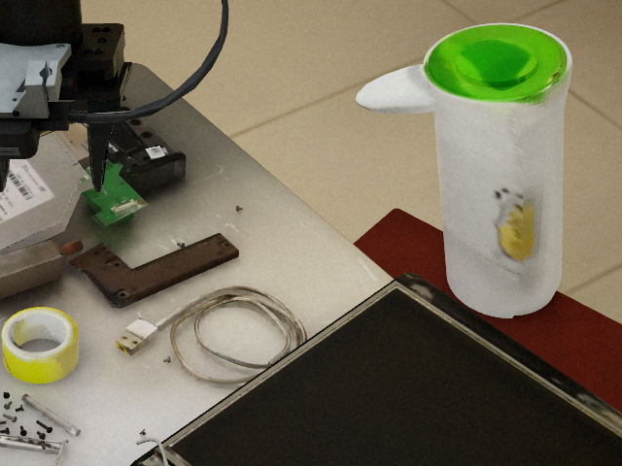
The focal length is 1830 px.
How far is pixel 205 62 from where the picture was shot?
109.4 centimetres

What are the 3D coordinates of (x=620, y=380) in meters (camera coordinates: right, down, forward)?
(0.262, 0.124, 1.552)

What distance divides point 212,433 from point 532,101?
50.3cm

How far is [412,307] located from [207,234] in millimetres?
190

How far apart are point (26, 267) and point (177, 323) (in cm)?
10.8

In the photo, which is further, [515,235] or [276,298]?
[515,235]

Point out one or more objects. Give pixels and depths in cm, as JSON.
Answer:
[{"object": "white usb cable", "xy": [145, 331], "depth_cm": 119.7}, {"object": "yellow white tape roll", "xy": [63, 364], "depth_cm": 116.3}]

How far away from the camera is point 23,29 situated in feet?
3.639

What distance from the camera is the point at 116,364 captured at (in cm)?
118.4

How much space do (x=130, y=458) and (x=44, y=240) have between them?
0.627ft

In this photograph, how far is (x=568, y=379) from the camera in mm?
1134

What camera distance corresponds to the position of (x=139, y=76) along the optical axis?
4.666ft

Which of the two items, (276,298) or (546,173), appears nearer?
(276,298)

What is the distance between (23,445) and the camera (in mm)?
1124

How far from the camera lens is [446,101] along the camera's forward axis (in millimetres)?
1474

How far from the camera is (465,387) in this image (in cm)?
111.3

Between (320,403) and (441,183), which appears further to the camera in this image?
(441,183)

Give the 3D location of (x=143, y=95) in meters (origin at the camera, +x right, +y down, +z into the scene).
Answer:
(-0.129, -0.106, 1.404)
